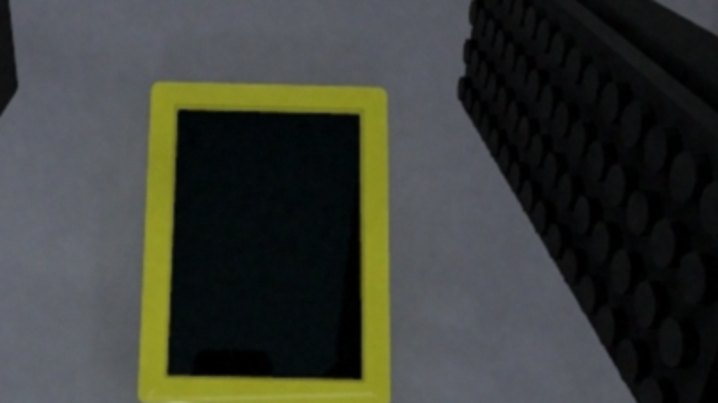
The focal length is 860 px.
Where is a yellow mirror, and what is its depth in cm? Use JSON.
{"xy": [312, 246], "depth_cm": 14.1}
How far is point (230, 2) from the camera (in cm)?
15.8
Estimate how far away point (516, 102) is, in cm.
8.5
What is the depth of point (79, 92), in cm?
15.4
